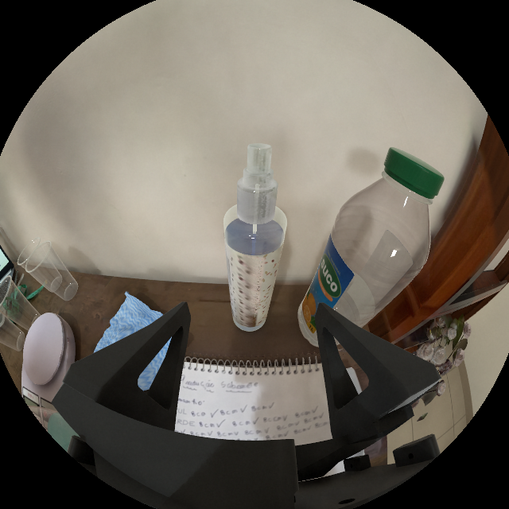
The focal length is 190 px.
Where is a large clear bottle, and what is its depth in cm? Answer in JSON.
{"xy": [365, 238], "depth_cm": 10.3}
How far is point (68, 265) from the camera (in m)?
0.30
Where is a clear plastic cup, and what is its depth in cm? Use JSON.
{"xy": [48, 259], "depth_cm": 17.8}
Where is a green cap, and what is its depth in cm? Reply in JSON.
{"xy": [432, 180], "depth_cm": 6.6}
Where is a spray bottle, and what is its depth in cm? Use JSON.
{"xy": [242, 238], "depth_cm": 11.9}
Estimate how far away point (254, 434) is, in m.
0.13
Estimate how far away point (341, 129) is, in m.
0.14
